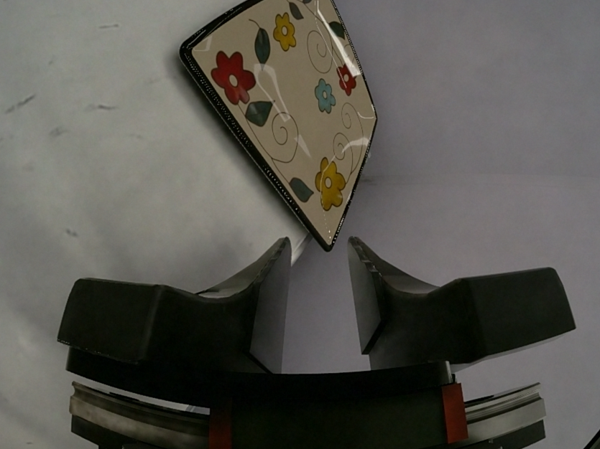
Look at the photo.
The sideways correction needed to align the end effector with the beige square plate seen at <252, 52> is 4.4 cm left.
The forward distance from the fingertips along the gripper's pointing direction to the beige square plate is 11.5 cm.
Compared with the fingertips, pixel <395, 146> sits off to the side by 11.6 cm right.
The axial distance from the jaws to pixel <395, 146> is 26.8 cm.
